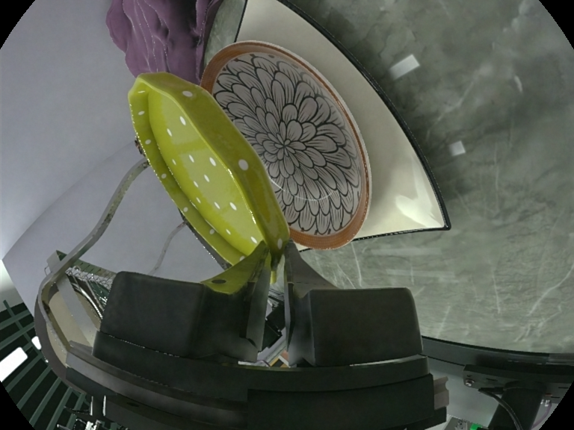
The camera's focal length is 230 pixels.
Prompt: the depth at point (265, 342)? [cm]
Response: 53.9 centimeters.

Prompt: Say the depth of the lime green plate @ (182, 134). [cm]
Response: It's about 15.0 centimeters away.

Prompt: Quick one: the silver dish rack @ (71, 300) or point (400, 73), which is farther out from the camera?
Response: Probably the silver dish rack @ (71, 300).

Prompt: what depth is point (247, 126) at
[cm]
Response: Point (247, 126) sits about 23.4 centimeters away.

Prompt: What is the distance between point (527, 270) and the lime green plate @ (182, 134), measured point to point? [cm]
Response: Around 28.9 centimeters.

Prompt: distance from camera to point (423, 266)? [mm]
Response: Somewhere near 194 millimeters.

